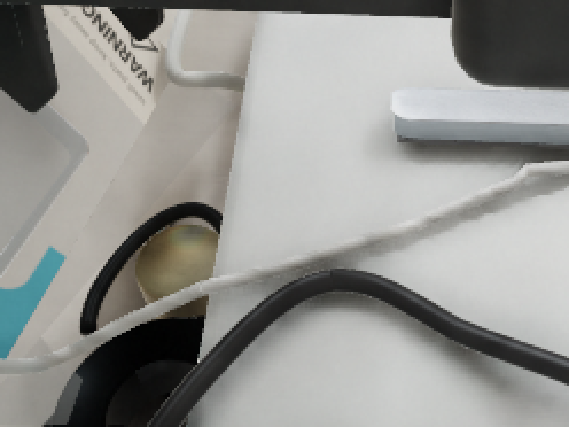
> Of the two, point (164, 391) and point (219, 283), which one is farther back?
It would be point (164, 391).
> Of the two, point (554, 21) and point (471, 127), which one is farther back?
It would be point (471, 127).
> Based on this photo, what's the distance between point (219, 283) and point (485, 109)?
Close to 8.8 centimeters.
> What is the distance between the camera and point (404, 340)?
22.7 centimeters, roughly.
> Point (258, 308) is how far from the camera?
22.9 centimeters from the camera.
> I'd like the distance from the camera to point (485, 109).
Close to 25.8 centimeters.
